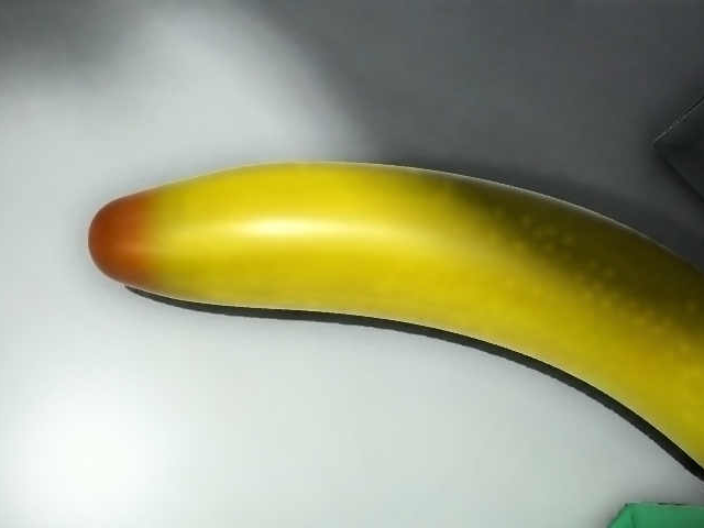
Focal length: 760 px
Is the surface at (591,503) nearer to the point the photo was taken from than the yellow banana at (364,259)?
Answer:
No
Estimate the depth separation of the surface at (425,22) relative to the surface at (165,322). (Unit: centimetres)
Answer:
3.1 centimetres
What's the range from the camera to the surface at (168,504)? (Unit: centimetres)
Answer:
16.4 centimetres
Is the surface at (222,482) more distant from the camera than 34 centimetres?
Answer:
No
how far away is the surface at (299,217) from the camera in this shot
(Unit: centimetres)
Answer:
15.3 centimetres
